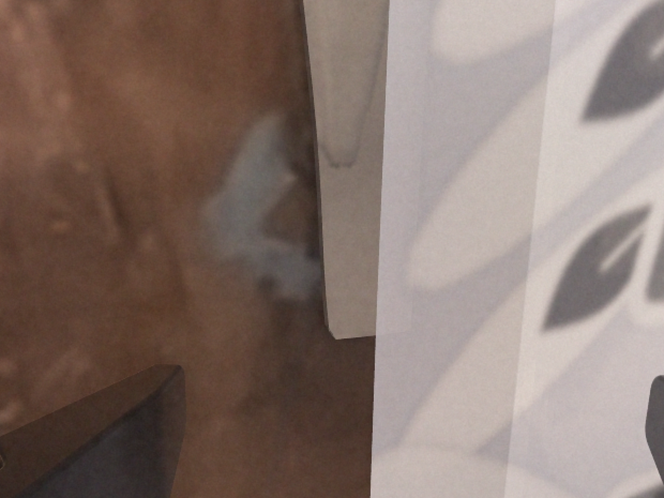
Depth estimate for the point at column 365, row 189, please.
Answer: Somewhere near 13.4 cm.
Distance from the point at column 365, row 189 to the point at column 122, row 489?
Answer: Close to 6.8 cm.
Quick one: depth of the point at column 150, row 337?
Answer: About 12.9 cm.
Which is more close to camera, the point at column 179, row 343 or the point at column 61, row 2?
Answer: That would be the point at column 61, row 2.
